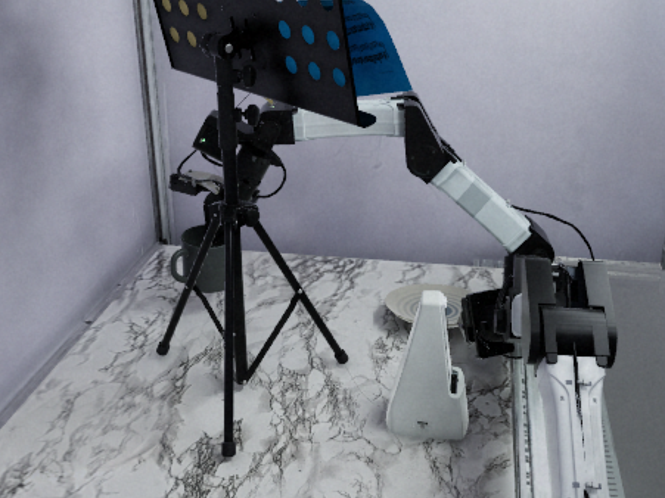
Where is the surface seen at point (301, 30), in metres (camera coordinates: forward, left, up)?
(0.983, 0.036, 0.255)

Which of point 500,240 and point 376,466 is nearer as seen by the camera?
point 376,466

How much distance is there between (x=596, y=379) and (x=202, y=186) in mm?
836

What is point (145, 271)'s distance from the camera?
163.0 centimetres

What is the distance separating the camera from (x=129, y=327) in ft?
4.705

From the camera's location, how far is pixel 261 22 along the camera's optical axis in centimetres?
103.5

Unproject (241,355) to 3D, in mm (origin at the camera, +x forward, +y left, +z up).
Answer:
(1233, 133, -156)

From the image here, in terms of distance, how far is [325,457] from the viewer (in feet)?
3.656

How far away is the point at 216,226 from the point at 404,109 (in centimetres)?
36.0

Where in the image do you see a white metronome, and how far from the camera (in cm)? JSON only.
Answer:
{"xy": [435, 411], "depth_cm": 113.1}

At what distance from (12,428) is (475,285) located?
831 millimetres

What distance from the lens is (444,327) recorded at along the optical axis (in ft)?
3.626

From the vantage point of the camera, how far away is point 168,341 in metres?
1.329

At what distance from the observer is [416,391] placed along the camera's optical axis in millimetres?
1128

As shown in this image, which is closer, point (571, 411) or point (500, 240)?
point (571, 411)

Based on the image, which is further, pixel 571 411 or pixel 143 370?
pixel 143 370

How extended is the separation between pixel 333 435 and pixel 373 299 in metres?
0.406

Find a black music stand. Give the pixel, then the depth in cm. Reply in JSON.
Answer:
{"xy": [245, 21], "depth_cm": 105.4}

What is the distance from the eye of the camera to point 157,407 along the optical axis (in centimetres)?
122.3
